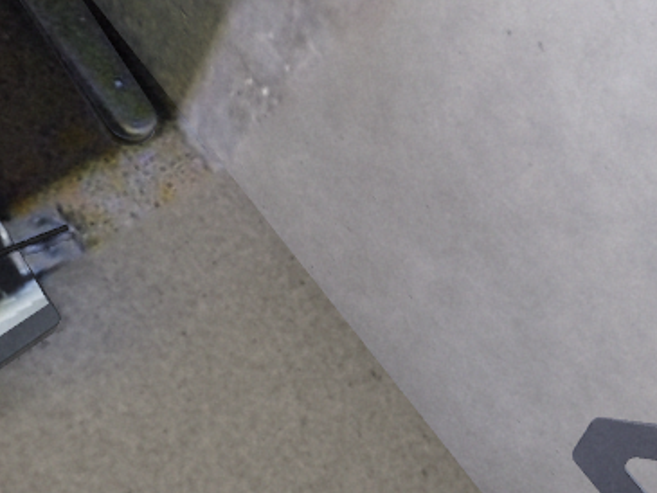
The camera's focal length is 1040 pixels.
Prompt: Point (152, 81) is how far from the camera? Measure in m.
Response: approximately 1.49 m

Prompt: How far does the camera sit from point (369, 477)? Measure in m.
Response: approximately 1.35 m

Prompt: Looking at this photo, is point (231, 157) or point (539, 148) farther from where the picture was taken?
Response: point (231, 157)

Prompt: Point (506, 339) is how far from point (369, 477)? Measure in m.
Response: approximately 0.31 m

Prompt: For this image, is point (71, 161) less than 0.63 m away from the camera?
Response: no

